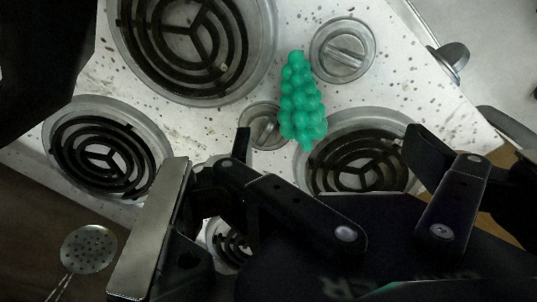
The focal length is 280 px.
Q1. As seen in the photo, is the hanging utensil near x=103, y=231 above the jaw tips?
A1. no

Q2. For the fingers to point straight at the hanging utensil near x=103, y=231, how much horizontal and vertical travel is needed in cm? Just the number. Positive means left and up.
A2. (19.9, -13.8)

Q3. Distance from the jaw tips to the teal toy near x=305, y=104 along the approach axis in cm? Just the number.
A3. 5.9

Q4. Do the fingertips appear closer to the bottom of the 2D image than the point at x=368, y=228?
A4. no

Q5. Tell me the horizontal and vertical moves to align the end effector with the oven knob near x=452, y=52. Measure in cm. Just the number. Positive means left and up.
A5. (-14.5, 2.3)

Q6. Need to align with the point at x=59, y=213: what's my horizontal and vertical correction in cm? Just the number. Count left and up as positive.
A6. (27.7, -15.2)

